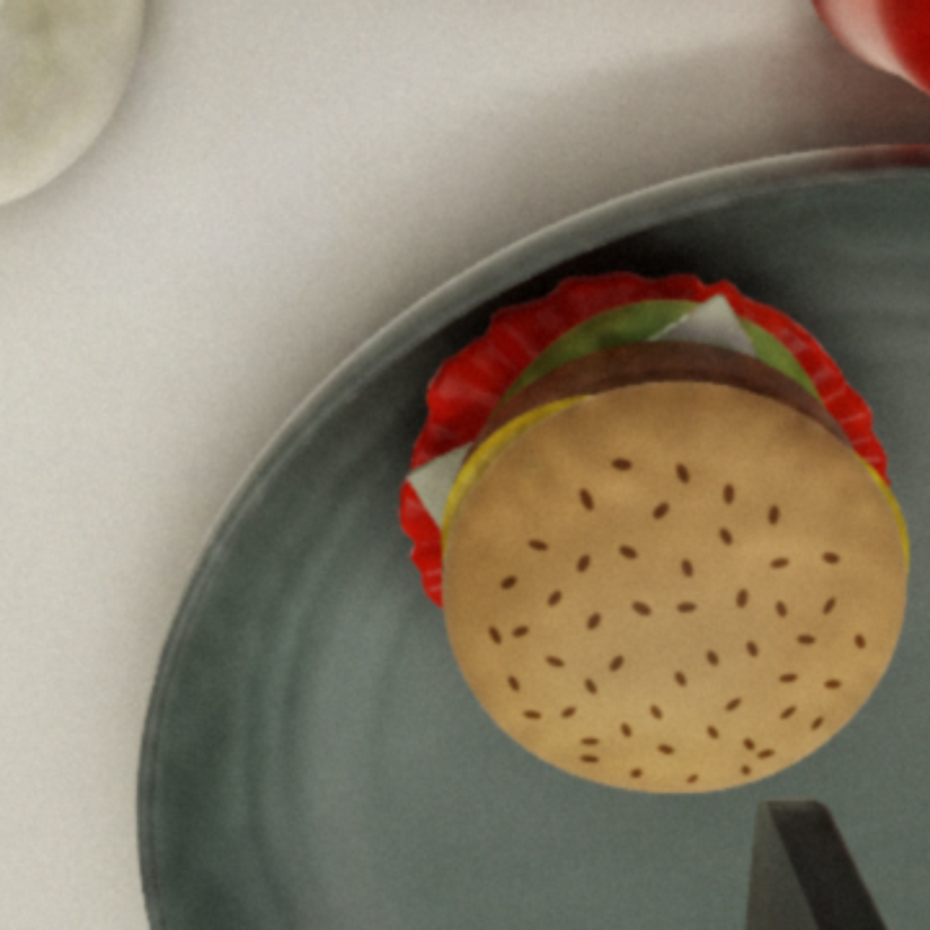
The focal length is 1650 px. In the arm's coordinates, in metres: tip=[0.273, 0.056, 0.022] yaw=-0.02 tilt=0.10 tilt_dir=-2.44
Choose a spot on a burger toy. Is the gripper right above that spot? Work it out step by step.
Burger toy: at (703, 636)
Where the gripper would land: (396, 426)
Gap right in the image ≈ 0.046 m
Gap up in the image ≈ -0.005 m
Image right, in the arm's axes = (cos(yaw), sin(yaw)) = (cos(-0.02), sin(-0.02)) = (1.000, -0.020)
Image up, in the arm's axes = (-sin(yaw), cos(yaw)) = (0.020, 1.000)
Move = gap right × image right + gap up × image up = 0.046 × (1.000, -0.020) + (-0.005) × (0.020, 1.000) = (0.046, -0.006) m
Target = tip + move = (0.273, 0.056) + (0.046, -0.006) = (0.319, 0.050) m
Length of the move = √(0.046² + (-0.006)²) = 0.046 m
Lined up (within 0.02 m)? 0.046 ≥ 0.02, so no
